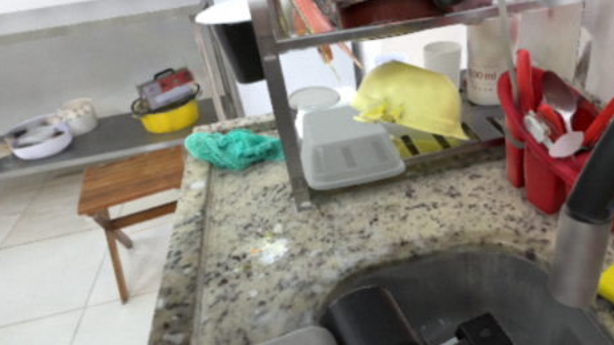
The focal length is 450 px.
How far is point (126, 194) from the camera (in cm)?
160.2
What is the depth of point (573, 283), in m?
0.225
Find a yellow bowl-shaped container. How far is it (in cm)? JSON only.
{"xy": [386, 88], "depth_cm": 61.8}
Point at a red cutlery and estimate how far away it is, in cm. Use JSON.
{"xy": [549, 117], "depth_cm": 46.1}
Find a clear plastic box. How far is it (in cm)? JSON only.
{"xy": [348, 143], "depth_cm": 55.0}
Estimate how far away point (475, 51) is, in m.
0.737
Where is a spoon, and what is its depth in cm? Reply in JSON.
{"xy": [569, 146], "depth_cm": 46.6}
